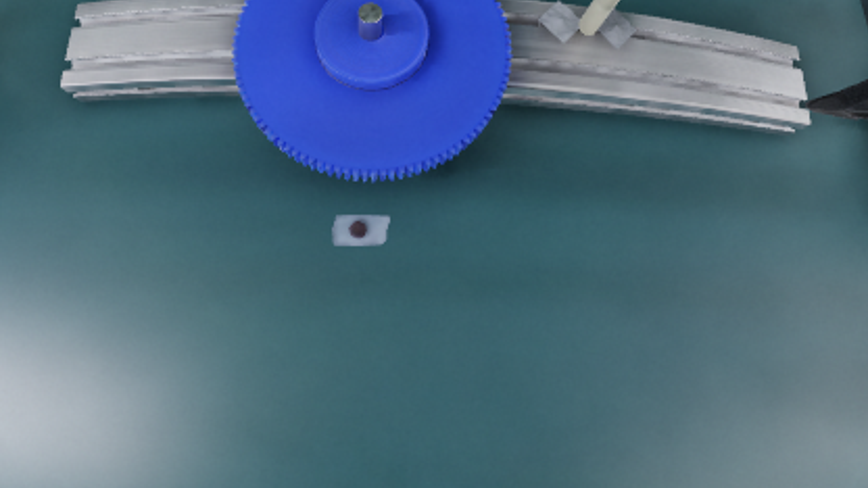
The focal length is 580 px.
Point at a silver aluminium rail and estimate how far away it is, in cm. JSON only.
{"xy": [677, 63], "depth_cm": 31.5}
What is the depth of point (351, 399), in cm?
32.6
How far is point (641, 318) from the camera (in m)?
0.328
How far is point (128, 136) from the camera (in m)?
0.347
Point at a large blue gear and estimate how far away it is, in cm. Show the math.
Location: (295, 61)
Edges: (233, 54), (511, 54)
Apparent size = 511 - 233 = 278 px
Physical size ≈ 15.0 cm
Depth = focal length · physical size / apparent size = 580 · 15.0 / 278 = 31.3 cm
